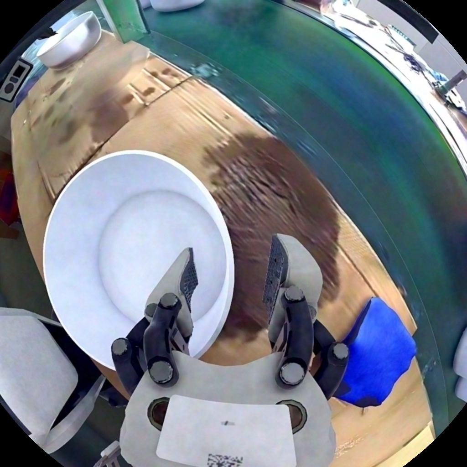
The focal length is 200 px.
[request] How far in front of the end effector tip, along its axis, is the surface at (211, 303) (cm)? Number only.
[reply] 0.5
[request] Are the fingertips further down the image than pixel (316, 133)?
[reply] yes
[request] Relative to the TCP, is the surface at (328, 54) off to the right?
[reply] yes
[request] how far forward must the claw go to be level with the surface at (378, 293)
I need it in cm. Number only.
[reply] 0.8
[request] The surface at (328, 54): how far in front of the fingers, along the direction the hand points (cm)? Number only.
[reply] 31.4
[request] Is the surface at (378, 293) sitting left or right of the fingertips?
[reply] right
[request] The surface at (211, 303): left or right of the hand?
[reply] left
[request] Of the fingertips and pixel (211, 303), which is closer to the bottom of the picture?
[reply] pixel (211, 303)
